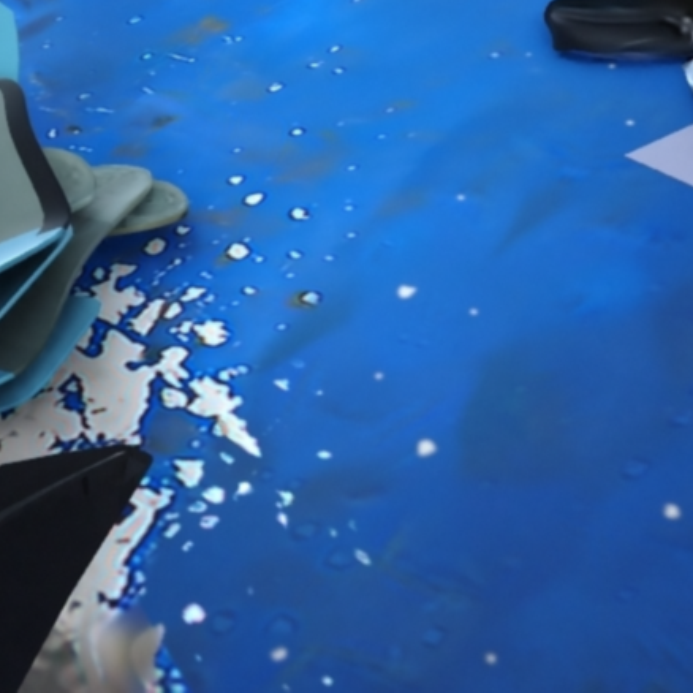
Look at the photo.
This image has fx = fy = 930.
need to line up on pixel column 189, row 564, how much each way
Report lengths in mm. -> Left by 104 mm; down by 186 mm
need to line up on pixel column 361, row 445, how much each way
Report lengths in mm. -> Left by 30 mm; down by 153 mm
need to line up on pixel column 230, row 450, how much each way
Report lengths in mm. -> Left by 94 mm; down by 156 mm
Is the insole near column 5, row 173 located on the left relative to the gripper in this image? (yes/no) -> Yes
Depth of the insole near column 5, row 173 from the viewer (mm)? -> 461 mm
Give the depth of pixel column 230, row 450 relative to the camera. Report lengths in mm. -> 448 mm
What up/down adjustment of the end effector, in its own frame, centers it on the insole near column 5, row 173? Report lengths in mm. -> Down by 30 mm
